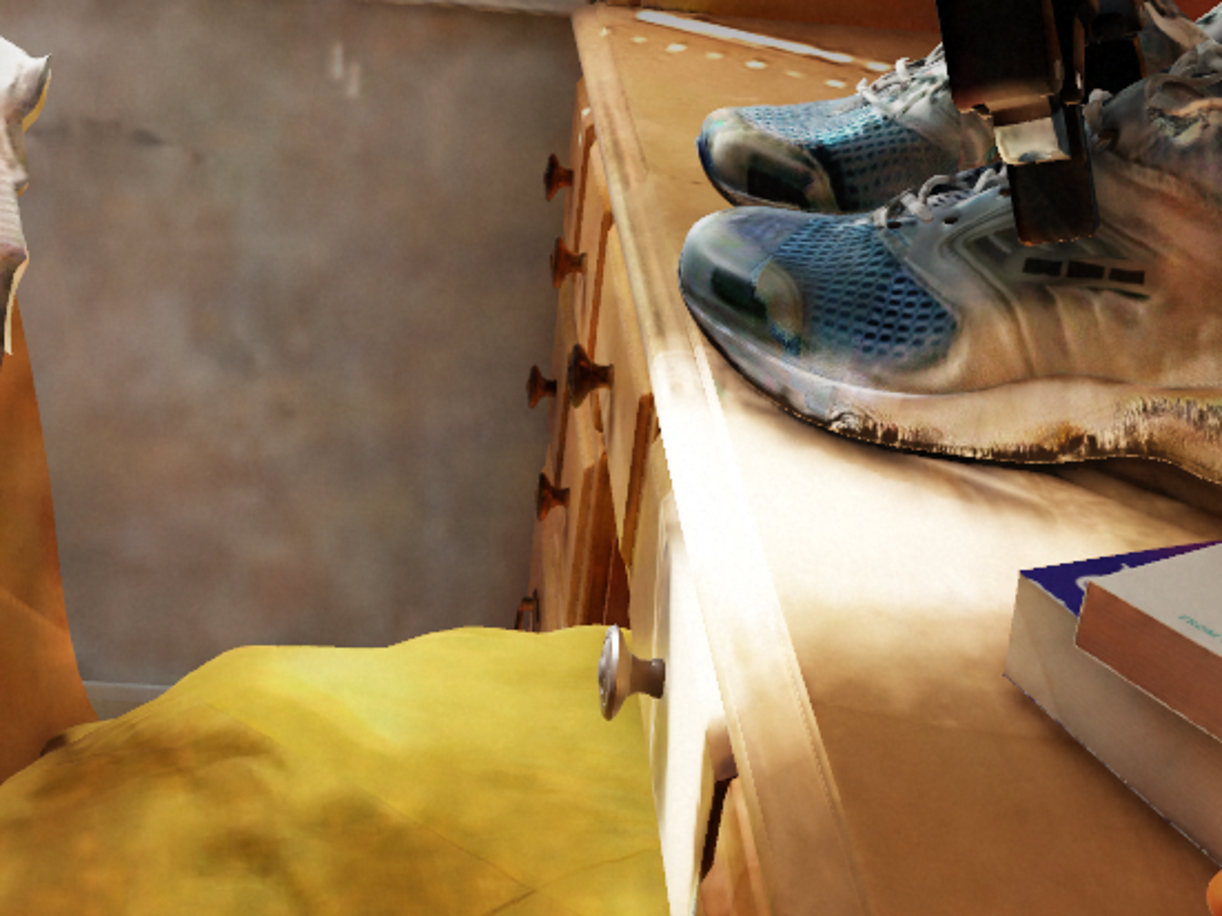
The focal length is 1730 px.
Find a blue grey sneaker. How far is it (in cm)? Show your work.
Position in the image: (1158, 322)
Opposite edges: (1101, 456), (1162, 69)
Span in the image = sqrt((1162 - 1101)**2 + (456 - 69)**2) = 392 px
Physical span ~ 11.2 cm
Depth = focal length * physical span / span in the image = 1730 * 11.2 / 392 = 49.4 cm
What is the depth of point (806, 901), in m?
0.350
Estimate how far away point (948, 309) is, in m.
0.516
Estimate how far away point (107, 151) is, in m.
1.312
